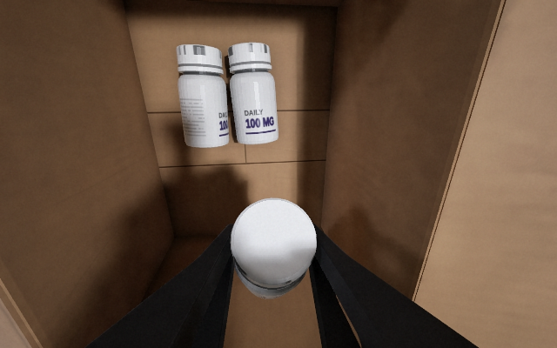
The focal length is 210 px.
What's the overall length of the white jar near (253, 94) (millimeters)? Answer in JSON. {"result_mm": 60}
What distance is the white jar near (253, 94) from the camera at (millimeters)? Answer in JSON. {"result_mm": 170}
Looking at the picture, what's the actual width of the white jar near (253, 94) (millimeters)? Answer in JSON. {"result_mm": 38}
